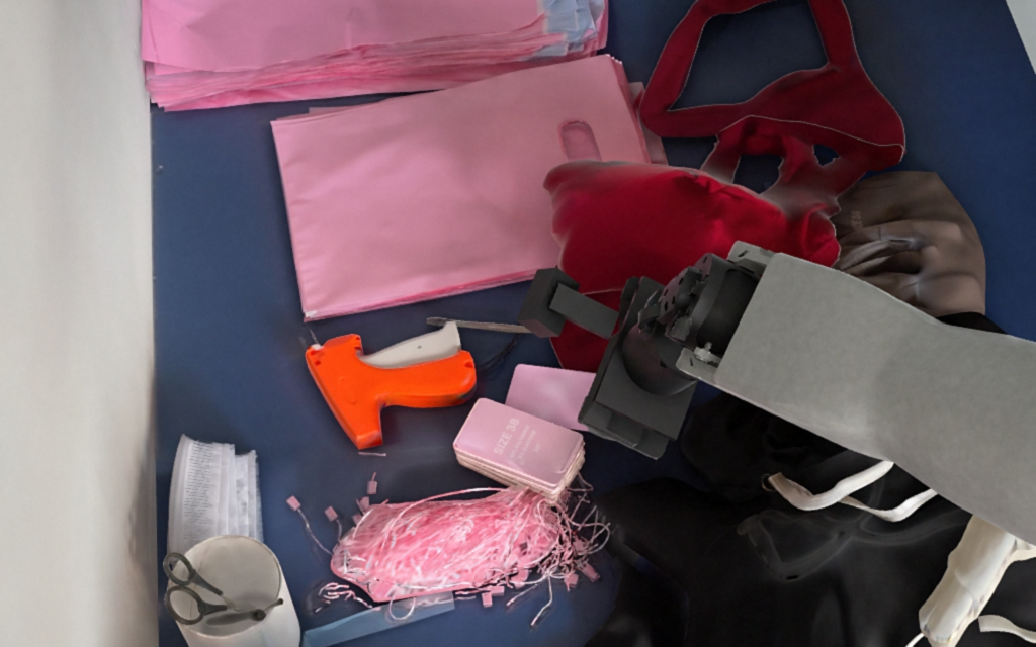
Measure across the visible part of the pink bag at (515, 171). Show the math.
Real size ~ 30.3 cm
Opposite edges: (287, 218), (640, 146)
Size in pixels = sqrt((640 - 287)**2 + (218 - 146)**2) = 360 px
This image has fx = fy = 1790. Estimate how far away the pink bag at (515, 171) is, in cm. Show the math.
Depth = focal length * real size / size in pixels = 1790 * 30.3 / 360 = 150.7 cm
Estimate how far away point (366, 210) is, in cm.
149.6
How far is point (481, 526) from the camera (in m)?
1.30
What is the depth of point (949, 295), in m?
1.36
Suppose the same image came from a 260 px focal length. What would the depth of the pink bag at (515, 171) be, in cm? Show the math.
Depth = focal length * real size / size in pixels = 260 * 30.3 / 360 = 21.9 cm
